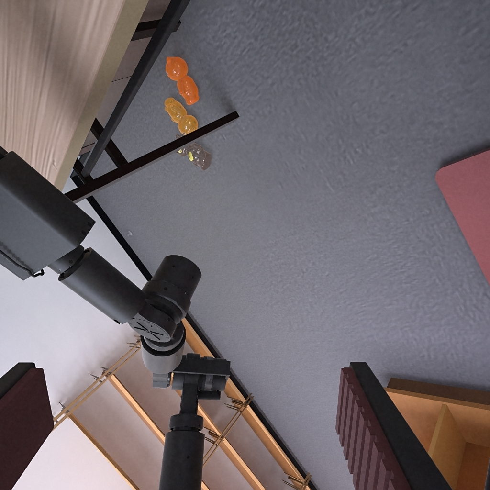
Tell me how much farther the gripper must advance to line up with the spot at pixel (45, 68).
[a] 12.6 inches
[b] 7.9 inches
[a]
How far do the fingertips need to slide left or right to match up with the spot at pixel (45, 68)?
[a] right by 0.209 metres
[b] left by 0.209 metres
[b]
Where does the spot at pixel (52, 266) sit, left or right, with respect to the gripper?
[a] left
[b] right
[a]
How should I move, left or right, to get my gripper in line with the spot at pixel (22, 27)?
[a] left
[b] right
[a]
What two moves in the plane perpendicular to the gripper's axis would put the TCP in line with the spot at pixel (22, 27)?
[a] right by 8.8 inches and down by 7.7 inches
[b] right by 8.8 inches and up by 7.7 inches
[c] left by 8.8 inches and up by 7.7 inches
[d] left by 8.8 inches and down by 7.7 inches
[c]
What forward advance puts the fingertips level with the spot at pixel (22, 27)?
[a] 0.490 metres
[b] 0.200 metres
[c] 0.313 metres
[c]
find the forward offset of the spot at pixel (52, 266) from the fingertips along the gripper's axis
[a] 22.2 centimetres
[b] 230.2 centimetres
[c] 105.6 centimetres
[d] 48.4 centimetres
[a]
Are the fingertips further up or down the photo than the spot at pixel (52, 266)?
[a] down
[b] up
[a]
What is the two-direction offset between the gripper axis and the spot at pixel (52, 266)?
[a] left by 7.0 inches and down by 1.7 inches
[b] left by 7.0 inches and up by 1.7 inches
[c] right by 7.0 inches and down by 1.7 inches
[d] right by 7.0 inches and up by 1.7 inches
[a]
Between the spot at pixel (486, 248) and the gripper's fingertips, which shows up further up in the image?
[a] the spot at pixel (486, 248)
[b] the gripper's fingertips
[a]
